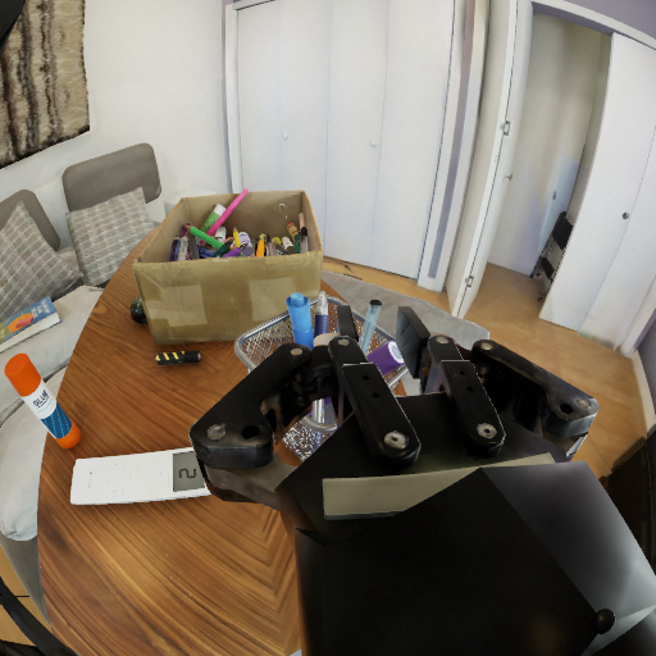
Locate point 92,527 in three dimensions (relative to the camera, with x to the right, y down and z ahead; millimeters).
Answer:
(-192, 162, 186)

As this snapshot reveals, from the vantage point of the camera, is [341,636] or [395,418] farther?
[395,418]

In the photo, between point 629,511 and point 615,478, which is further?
point 615,478

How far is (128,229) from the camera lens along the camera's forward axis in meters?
1.361

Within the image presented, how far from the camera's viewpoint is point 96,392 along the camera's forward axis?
11.51 inches

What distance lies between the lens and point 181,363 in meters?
0.331

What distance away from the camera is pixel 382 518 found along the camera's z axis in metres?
0.061

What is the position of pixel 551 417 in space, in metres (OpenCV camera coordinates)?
(0.072, 0.029, 0.087)

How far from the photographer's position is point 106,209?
1341 millimetres

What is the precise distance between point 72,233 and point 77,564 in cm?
162.0

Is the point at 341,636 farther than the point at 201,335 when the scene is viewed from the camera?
No

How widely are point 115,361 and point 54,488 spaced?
16.7cm

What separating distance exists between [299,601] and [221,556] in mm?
196

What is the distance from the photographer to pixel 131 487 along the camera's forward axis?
0.680ft

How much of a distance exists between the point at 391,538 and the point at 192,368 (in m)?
0.331

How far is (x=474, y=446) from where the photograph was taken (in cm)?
7.4

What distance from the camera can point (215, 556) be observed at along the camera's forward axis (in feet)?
0.626
